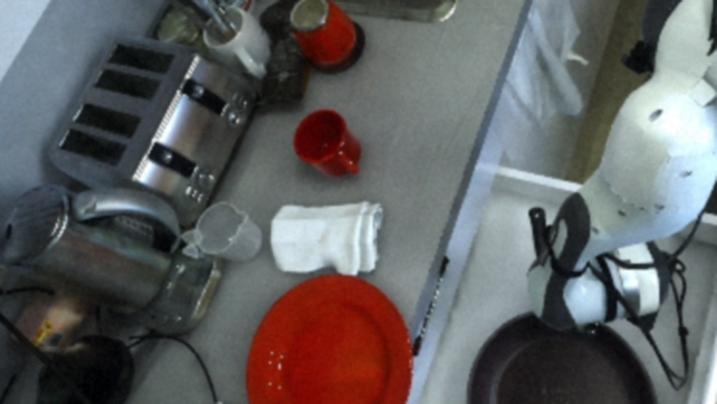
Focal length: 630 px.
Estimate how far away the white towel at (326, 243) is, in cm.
97.2
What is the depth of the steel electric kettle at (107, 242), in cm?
94.5
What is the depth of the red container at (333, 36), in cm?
109.7
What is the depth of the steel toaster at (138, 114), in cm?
107.2
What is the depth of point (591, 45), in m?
1.686
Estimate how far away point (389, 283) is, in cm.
92.7
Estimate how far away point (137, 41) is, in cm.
109.7
